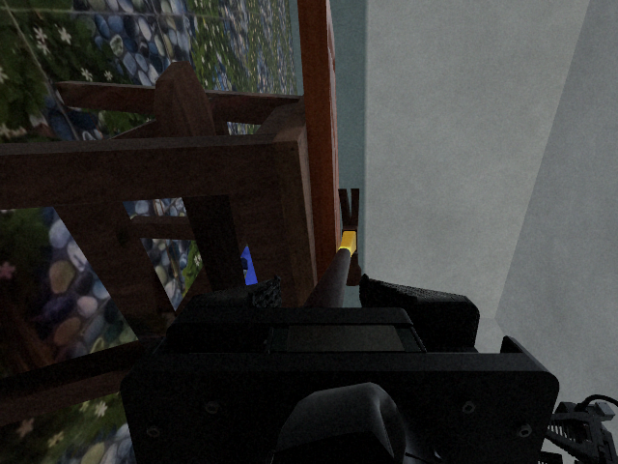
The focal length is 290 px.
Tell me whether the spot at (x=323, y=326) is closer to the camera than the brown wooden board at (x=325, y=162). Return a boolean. true
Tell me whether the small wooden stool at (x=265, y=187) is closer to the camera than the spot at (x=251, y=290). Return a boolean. false
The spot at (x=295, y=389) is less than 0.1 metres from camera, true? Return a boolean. true
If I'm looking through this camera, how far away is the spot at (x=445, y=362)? about 6.9 centimetres
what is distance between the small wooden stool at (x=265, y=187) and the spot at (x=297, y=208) about 2.9 centimetres
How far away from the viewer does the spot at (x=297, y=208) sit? about 22.4 centimetres
